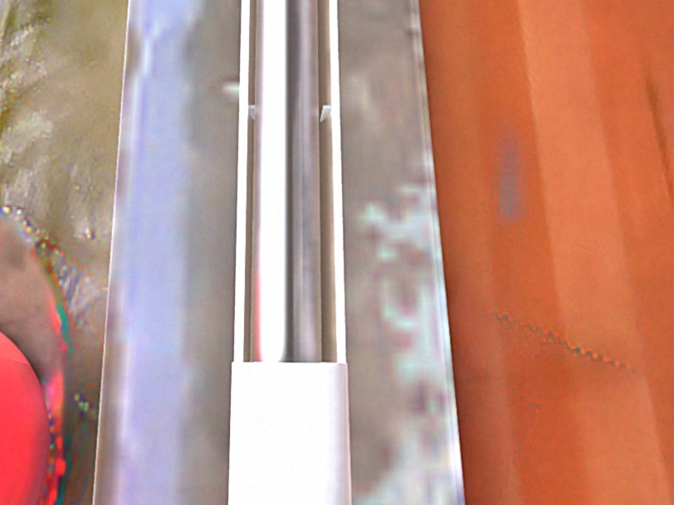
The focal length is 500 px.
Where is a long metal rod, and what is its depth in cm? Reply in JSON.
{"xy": [279, 339], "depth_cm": 14.6}
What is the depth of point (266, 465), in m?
0.13
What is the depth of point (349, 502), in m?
0.14
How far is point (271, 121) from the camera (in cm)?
16.2
